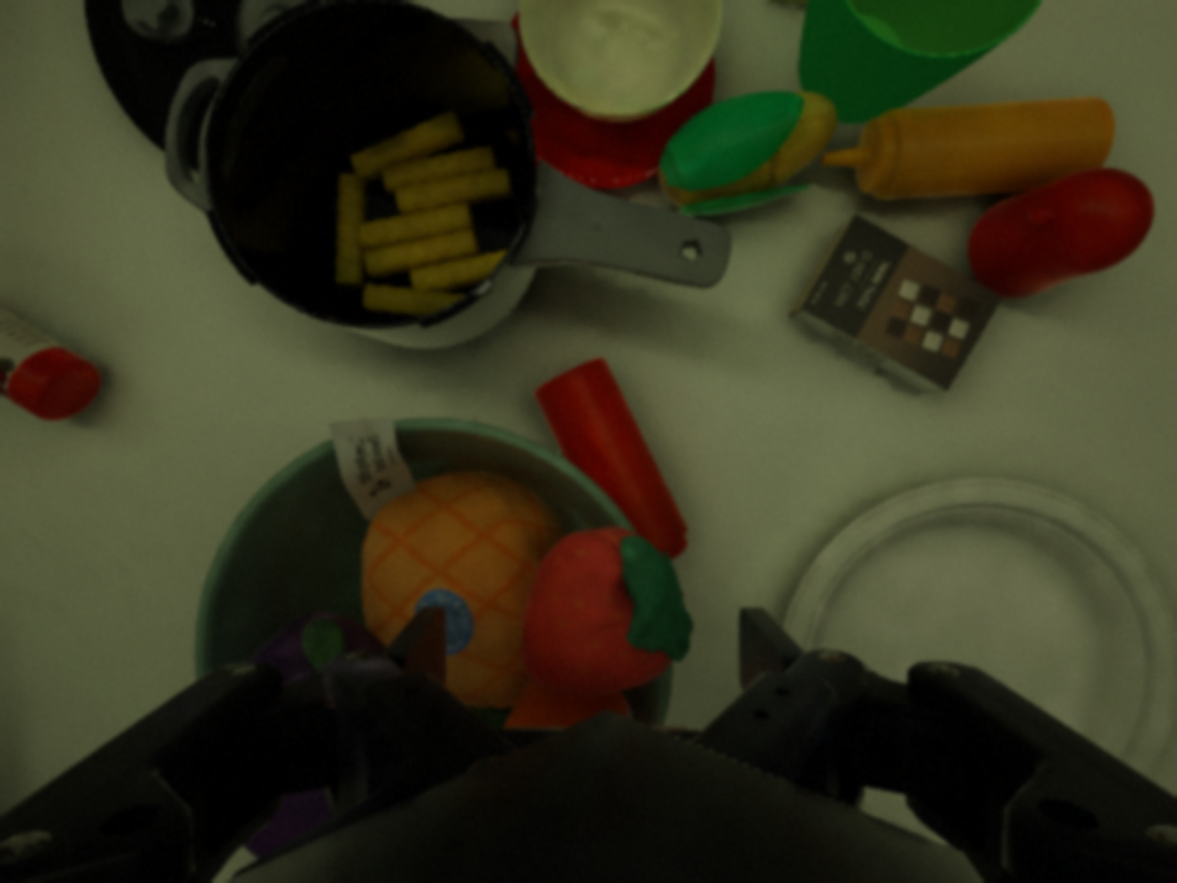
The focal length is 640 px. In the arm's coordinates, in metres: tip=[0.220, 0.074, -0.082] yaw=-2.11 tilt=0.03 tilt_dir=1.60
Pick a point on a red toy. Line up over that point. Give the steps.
Red toy: at (1077, 205)
Where the gripper would land: (593, 628)
Error right in the image: about 0.180 m
Error up in the image: about 0.141 m
Image right, in the arm's axes = (cos(yaw), sin(yaw)) = (cos(-2.11), sin(-2.11)) = (-0.513, -0.858)
Image up, in the arm's axes = (-sin(yaw), cos(yaw)) = (0.858, -0.513)
Move = error right * image right + error up * image up = 0.180 * (-0.513, -0.858) + 0.141 * (0.858, -0.513) = (0.029, -0.227) m
Target = tip + move = (0.220, 0.074) + (0.029, -0.227) = (0.249, -0.153) m
Distance to move = sqrt(0.029^2 + (-0.227)^2) = 0.229 m
Lined up already (within 0.02 m)? 0.229 >= 0.02, so no
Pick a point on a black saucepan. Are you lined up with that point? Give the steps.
Black saucepan: at (286, 93)
Where the gripper would land: (593, 628)
Error right in the image: about -0.118 m
Error up in the image: about 0.183 m
Image right, in the arm's axes = (cos(yaw), sin(yaw)) = (cos(-2.11), sin(-2.11)) = (-0.513, -0.858)
Image up, in the arm's axes = (-sin(yaw), cos(yaw)) = (0.858, -0.513)
Move = error right * image right + error up * image up = -0.118 * (-0.513, -0.858) + 0.183 * (0.858, -0.513) = (0.218, 0.007) m
Target = tip + move = (0.220, 0.074) + (0.218, 0.007) = (0.438, 0.081) m
Distance to move = sqrt(0.218^2 + 0.007^2) = 0.218 m
Lined up (within 0.02 m)? 0.218 >= 0.02, so no
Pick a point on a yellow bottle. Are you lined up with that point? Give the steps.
Yellow bottle: at (964, 155)
Where the gripper would land: (593, 628)
Error right in the image: about 0.151 m
Error up in the image: about 0.168 m
Image right, in the arm's axes = (cos(yaw), sin(yaw)) = (cos(-2.11), sin(-2.11)) = (-0.513, -0.858)
Image up, in the arm's axes = (-sin(yaw), cos(yaw)) = (0.858, -0.513)
Move = error right * image right + error up * image up = 0.151 * (-0.513, -0.858) + 0.168 * (0.858, -0.513) = (0.067, -0.216) m
Target = tip + move = (0.220, 0.074) + (0.067, -0.216) = (0.287, -0.142) m
Distance to move = sqrt(0.067^2 + (-0.216)^2) = 0.226 m
Lined up (within 0.02 m)? 0.226 >= 0.02, so no
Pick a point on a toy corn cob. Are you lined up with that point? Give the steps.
Toy corn cob: at (766, 141)
Where the gripper would land: (593, 628)
Error right in the image: about 0.068 m
Error up in the image: about 0.171 m
Image right, in the arm's axes = (cos(yaw), sin(yaw)) = (cos(-2.11), sin(-2.11)) = (-0.513, -0.858)
Image up, in the arm's axes = (-sin(yaw), cos(yaw)) = (0.858, -0.513)
Move = error right * image right + error up * image up = 0.068 * (-0.513, -0.858) + 0.171 * (0.858, -0.513) = (0.112, -0.146) m
Target = tip + move = (0.220, 0.074) + (0.112, -0.146) = (0.332, -0.072) m
Distance to move = sqrt(0.112^2 + (-0.146)^2) = 0.184 m
Lined up (within 0.02 m)? 0.184 >= 0.02, so no
